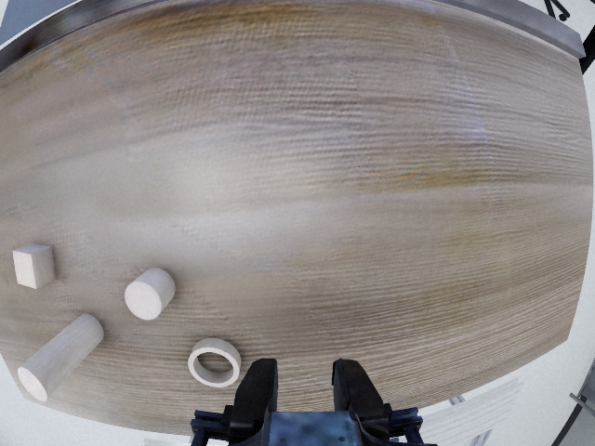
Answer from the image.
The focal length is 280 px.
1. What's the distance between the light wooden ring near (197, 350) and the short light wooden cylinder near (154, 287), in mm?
62
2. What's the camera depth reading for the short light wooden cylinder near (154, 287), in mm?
165
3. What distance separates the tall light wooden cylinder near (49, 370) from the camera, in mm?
119
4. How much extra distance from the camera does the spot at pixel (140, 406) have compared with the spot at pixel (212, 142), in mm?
31
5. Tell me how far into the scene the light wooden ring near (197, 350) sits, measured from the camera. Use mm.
189
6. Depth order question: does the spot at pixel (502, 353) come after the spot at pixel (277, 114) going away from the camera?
Yes
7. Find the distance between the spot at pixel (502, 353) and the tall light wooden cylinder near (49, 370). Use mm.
424
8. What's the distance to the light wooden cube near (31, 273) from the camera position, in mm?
155
